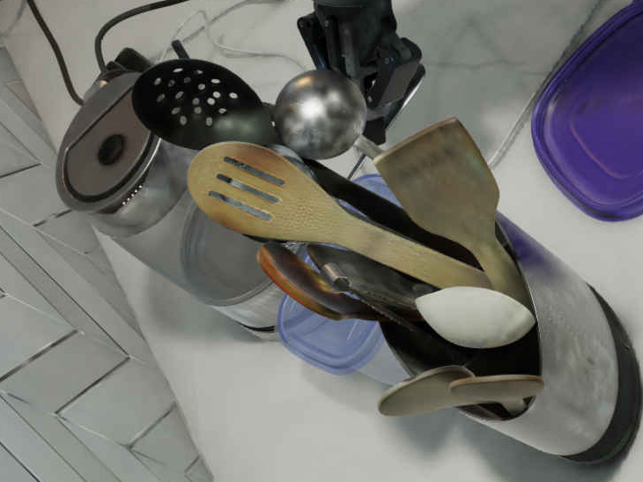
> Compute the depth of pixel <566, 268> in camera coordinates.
Measured from the camera, pixel <566, 268> is 1.33m away.
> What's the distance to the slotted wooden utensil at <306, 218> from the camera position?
The depth of the slotted wooden utensil at <306, 218> is 1.27m.
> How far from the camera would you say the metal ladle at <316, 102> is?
The distance between the camera and the metal ladle at <316, 102> comes out to 1.30m.
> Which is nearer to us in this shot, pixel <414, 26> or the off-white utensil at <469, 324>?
Between pixel <414, 26> and the off-white utensil at <469, 324>, the one that comes first in depth is the off-white utensil at <469, 324>.
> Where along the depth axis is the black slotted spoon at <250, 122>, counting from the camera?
Seen from the camera, the black slotted spoon at <250, 122> lies at a depth of 1.32m.
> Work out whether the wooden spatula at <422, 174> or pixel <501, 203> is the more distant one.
Of the wooden spatula at <422, 174> and pixel <501, 203>, the camera is farther from pixel <501, 203>.
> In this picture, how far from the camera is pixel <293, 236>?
The z-distance from the camera to pixel <293, 236> is 1.28m.
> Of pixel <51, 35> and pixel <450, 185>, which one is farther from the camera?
Measured from the camera, the farther of pixel <450, 185> and pixel <51, 35> is pixel <51, 35>.
